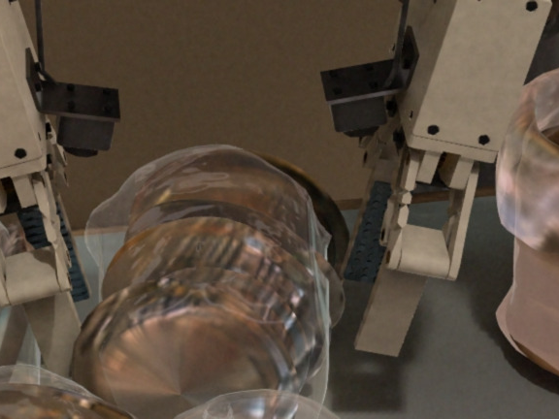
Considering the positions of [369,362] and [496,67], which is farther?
[369,362]

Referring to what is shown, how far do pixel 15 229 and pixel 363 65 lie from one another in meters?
0.178

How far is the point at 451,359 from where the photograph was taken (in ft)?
4.199

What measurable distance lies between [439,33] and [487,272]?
24.7 centimetres

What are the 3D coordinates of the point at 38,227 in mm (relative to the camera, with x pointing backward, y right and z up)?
(-1223, -111, -8)

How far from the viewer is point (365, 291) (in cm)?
133.2

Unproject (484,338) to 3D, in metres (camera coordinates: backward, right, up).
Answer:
(-1.294, 0.100, -0.063)

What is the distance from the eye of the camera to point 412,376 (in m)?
1.268

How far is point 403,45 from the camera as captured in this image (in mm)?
1170

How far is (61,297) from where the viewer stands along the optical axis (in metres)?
1.170

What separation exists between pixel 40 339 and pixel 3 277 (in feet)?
0.151

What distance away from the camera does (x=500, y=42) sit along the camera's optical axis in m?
1.118

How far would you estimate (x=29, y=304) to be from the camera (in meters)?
1.171

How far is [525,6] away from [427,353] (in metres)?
0.235

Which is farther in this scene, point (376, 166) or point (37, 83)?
point (376, 166)

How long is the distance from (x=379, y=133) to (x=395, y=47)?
4.2cm

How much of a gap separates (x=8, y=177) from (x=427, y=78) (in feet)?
0.611

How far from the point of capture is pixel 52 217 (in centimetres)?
115.7

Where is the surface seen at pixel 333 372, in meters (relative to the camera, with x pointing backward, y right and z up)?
(-1.273, 0.026, -0.078)

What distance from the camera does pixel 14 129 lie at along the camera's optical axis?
1.120m
